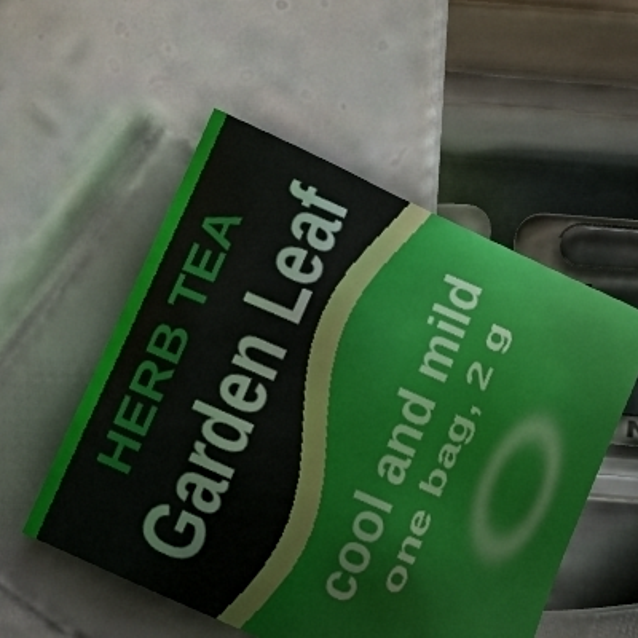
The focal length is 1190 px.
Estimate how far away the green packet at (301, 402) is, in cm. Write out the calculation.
Real span ≈ 7.1 cm
Edge pixels: (119, 320), (575, 527)
Span in pixels = √((575 - 119)² + (527 - 320)²) = 501 px
Depth = focal length · real span / span in pixels = 1190 · 7.1 / 501 = 16.9 cm
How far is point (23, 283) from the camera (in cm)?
17.5
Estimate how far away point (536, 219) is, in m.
0.310
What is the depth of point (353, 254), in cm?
17.0
